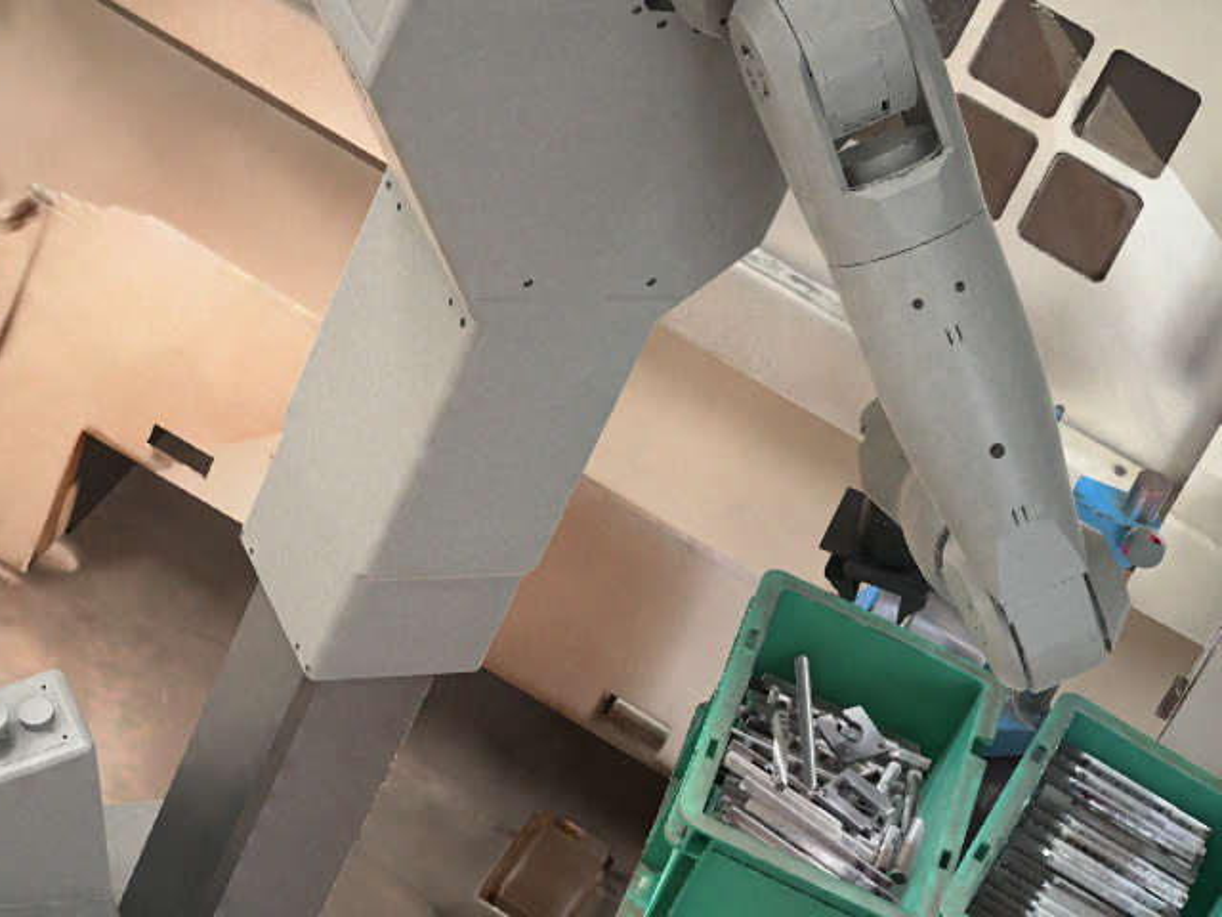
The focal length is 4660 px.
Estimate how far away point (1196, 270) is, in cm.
391.6
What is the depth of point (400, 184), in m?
3.45
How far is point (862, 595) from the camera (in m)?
3.92
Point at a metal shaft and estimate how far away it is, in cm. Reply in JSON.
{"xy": [1054, 828], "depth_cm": 365.1}
